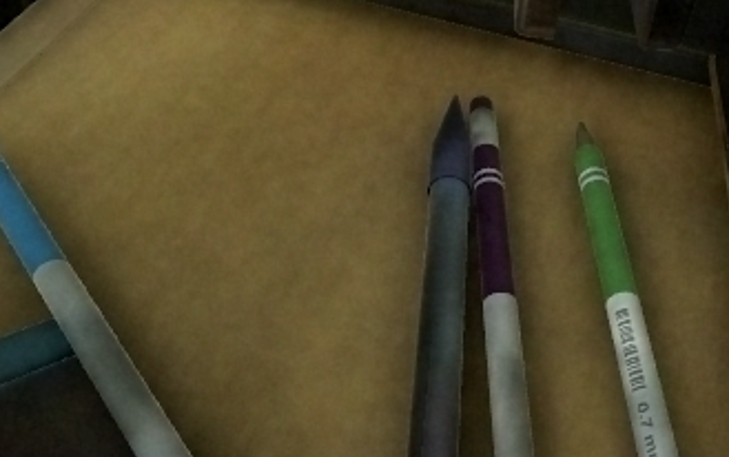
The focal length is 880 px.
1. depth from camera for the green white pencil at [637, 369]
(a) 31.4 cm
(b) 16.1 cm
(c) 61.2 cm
b
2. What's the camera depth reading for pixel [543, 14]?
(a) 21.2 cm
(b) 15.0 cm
b
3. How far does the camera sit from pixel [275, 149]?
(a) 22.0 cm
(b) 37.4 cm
a
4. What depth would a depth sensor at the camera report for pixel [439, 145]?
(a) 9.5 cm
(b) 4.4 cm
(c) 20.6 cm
c
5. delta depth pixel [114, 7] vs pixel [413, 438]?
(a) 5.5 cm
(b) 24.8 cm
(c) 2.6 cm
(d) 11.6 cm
d
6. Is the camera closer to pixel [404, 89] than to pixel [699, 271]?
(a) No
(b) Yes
a
